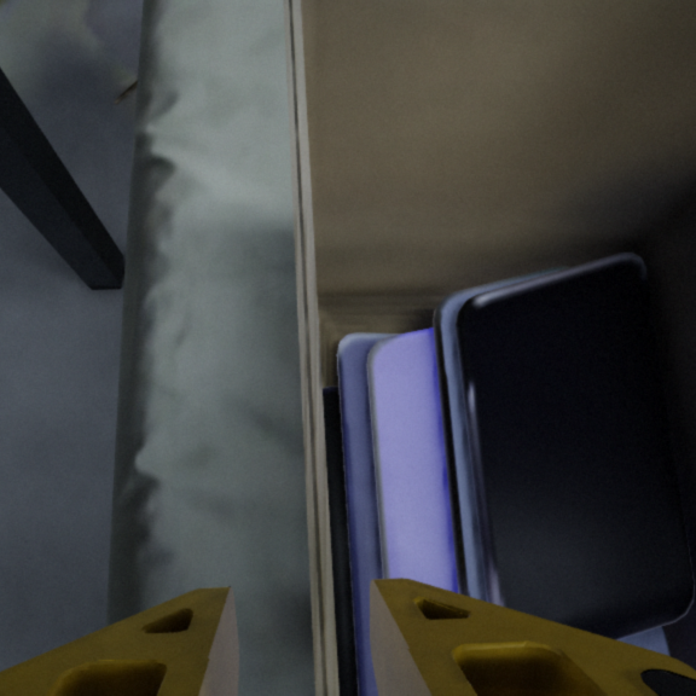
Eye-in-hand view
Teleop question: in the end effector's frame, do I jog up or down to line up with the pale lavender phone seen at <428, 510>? For pointing at the pale lavender phone seen at <428, 510>, the required vertical shift in the tool frame is down.
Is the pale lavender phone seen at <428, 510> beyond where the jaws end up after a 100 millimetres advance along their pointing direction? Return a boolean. True
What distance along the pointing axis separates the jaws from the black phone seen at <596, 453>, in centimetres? About 13.1 centimetres along the axis.
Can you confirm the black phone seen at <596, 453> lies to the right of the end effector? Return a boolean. True
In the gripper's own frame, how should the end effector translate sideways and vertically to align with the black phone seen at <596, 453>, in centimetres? Move 11.7 centimetres to the right and 5.5 centimetres down.
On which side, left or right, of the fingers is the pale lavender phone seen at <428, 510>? My answer: right.
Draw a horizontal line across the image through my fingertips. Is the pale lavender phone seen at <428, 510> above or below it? In the image, the pale lavender phone seen at <428, 510> is above the fingertips.
